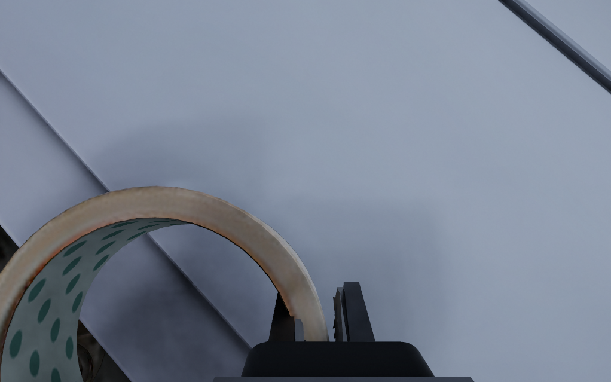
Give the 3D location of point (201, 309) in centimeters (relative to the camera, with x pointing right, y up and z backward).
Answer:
(-4.8, -5.5, -23.5)

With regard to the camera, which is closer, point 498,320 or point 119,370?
point 498,320

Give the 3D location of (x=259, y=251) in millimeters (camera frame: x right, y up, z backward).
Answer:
(-12, -16, -134)

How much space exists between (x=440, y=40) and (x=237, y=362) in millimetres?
177

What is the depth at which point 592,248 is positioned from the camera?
0.727ft

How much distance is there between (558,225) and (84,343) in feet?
0.818

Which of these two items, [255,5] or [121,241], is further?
[255,5]

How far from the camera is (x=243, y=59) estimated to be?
9.74 inches

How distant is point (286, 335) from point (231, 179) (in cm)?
12.2

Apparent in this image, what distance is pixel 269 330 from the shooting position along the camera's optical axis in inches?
8.81

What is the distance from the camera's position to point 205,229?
234mm

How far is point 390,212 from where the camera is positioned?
23.0 centimetres

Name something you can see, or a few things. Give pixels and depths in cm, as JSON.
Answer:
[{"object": "beige masking tape roll", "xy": [84, 229], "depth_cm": 13.4}]

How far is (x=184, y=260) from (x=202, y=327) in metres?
0.032

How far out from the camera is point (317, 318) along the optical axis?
0.132 m

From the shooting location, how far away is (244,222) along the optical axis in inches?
5.29

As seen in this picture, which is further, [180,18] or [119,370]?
[119,370]

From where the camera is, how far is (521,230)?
0.225 m
